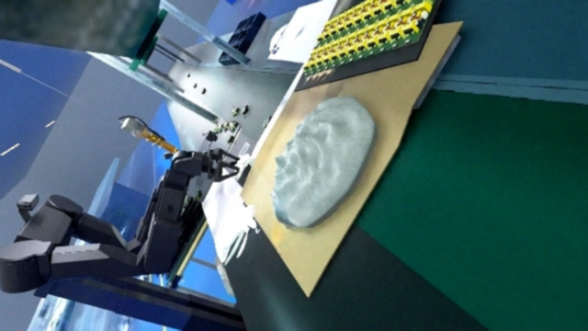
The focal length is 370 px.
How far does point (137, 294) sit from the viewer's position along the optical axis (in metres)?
1.363

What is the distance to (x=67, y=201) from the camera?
143.9cm

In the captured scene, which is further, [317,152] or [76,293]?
[76,293]

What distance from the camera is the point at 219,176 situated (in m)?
1.104

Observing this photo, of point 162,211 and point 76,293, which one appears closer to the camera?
point 162,211

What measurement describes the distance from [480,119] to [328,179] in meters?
0.271

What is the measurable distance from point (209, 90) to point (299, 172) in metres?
1.922

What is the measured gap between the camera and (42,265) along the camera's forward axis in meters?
1.037

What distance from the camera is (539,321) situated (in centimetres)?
35.7

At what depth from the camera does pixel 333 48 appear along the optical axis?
96.3 centimetres

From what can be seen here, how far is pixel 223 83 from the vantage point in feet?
7.262

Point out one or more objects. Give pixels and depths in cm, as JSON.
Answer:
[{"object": "brown cardboard sheet", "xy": [388, 94], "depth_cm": 69.5}, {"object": "gray plastic bag", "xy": [333, 146], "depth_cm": 69.5}, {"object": "white strip", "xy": [262, 139], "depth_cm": 115.6}]

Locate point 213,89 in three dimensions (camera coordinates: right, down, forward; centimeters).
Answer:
(-52.6, -49.6, 239.3)

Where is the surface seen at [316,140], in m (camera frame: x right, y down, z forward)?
(0.044, -0.050, 0.722)

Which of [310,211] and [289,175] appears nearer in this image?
[310,211]

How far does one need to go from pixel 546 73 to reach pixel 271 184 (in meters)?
0.659

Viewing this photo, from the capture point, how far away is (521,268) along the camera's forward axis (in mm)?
392

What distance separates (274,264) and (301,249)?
0.340 ft
